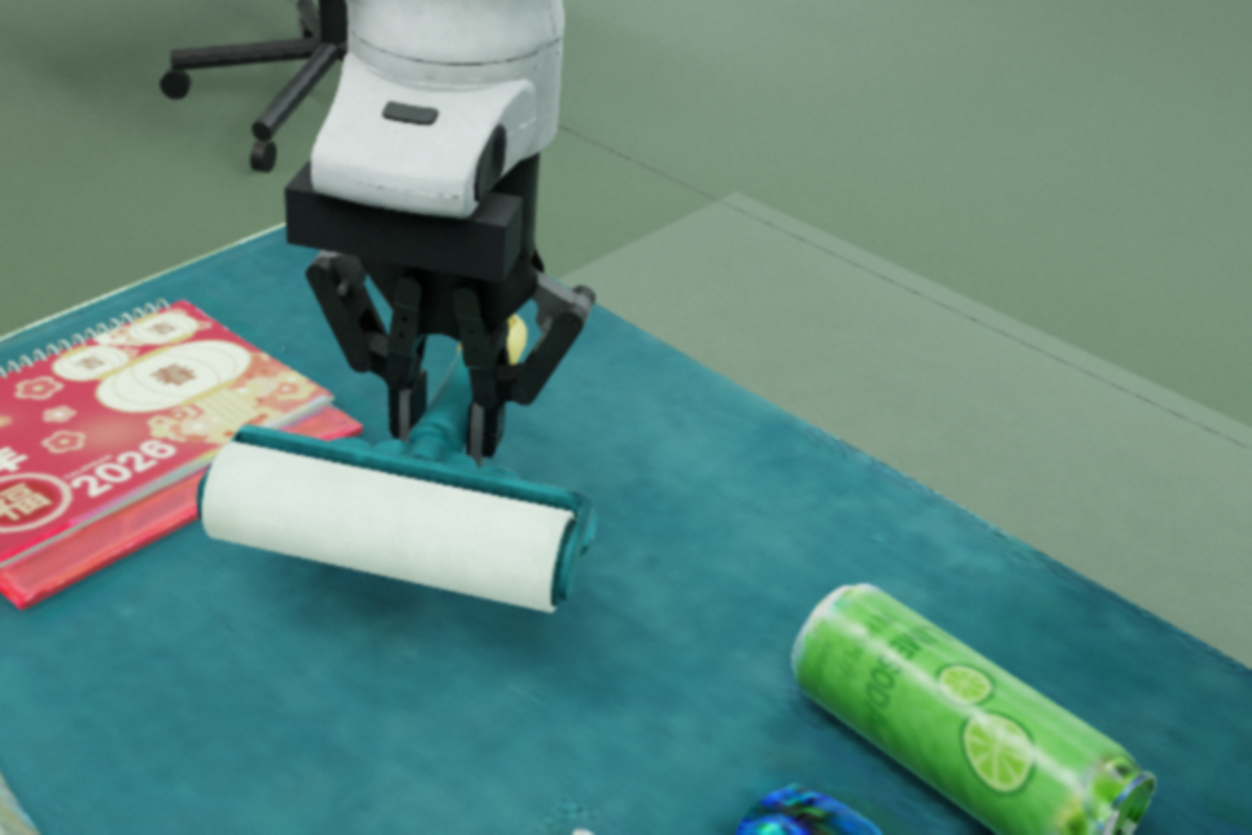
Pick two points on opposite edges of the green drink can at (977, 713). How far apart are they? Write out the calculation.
Real size ≈ 5.7 cm
Edge pixels: (931, 785), (1006, 670)
Size in pixels = √((1006 − 931)² + (785 − 670)²) = 137 px
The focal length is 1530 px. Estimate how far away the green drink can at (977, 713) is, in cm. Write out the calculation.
Distance from the camera = focal length × real size ÷ size in pixels = 1530 × 5.7 ÷ 137 = 63.7 cm
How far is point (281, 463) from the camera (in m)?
0.67
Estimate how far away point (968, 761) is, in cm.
61.6
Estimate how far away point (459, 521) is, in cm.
64.5
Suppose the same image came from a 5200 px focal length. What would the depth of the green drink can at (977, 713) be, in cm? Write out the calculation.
Distance from the camera = focal length × real size ÷ size in pixels = 5200 × 5.7 ÷ 137 = 216.4 cm
